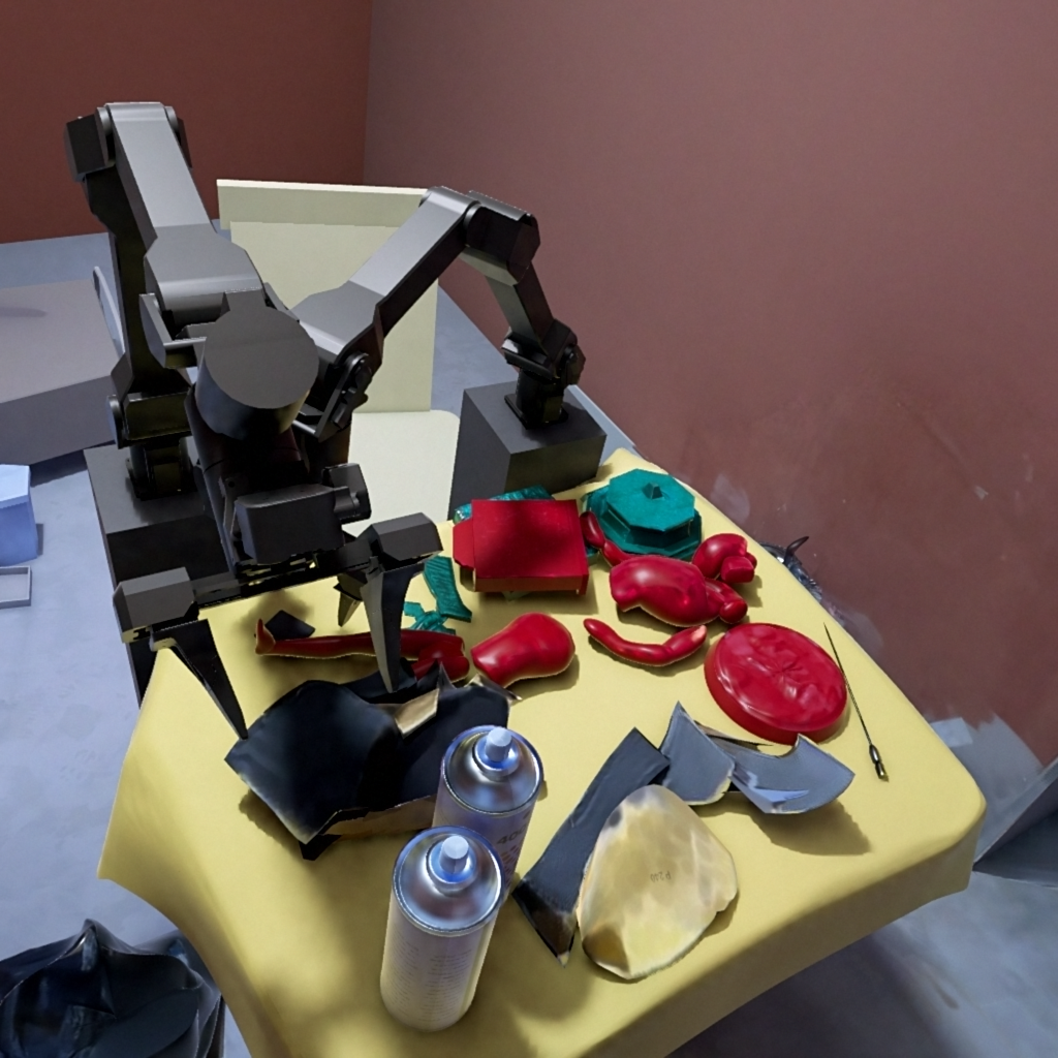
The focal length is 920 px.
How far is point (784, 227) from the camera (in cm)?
164.4
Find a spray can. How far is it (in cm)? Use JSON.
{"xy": [437, 947], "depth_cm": 54.6}
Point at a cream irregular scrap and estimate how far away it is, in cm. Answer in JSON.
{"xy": [635, 889], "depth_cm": 72.7}
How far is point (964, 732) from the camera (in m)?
1.569
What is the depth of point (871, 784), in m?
0.848
